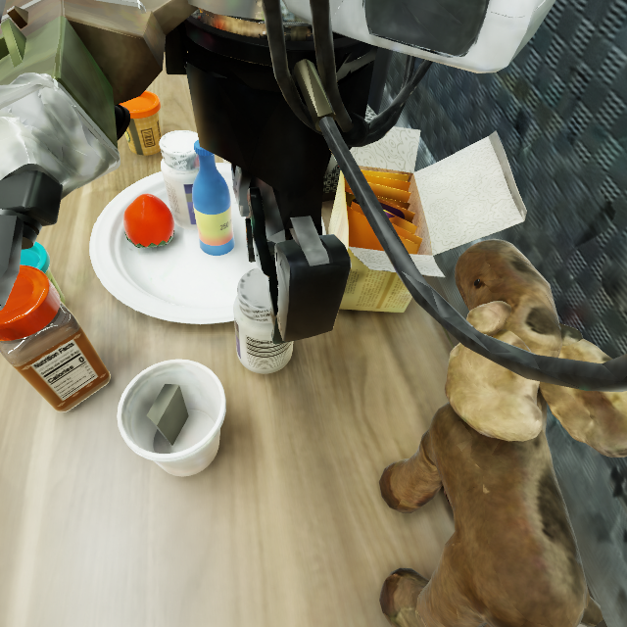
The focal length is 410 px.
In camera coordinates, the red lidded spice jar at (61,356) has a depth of 259mm.
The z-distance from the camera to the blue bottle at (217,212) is 358mm.
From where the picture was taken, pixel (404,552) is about 267mm away.
